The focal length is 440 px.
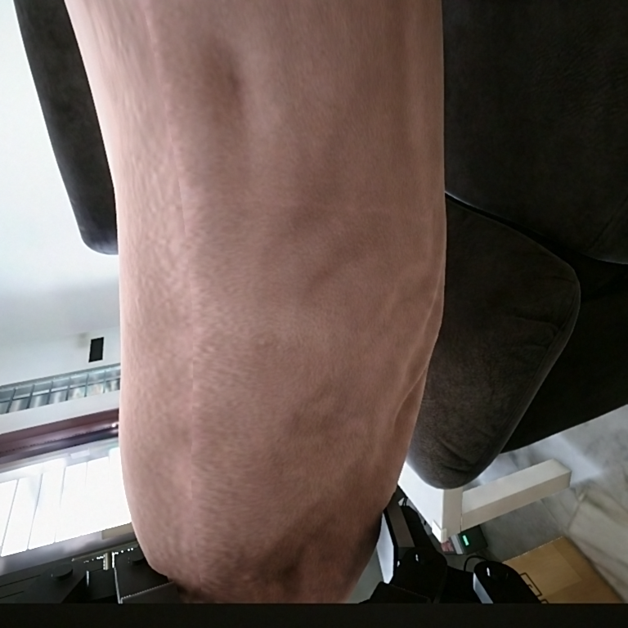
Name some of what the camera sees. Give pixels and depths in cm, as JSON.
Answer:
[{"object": "white side table", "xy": [456, 508], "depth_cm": 89.0}]

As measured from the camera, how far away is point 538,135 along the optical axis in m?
0.388

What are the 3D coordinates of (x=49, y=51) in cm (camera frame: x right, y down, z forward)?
(-41.1, -40.7, 67.7)

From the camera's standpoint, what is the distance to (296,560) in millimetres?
127

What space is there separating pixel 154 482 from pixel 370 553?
3.09 inches

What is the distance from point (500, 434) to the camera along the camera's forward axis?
41.2 centimetres

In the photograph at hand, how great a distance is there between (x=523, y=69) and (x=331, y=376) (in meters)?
0.382

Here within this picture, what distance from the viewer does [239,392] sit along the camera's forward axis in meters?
0.121

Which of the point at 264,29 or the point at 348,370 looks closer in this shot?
the point at 264,29

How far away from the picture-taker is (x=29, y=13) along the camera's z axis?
663 mm

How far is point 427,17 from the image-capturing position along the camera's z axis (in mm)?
167

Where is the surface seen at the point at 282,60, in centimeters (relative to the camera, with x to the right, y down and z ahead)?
(-0.8, -6.7, 11.6)

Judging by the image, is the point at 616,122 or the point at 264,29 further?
the point at 616,122

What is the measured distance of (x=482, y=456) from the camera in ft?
1.392

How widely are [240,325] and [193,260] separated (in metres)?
0.022

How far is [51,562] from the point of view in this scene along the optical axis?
3.565 ft

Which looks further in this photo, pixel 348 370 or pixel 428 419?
pixel 428 419
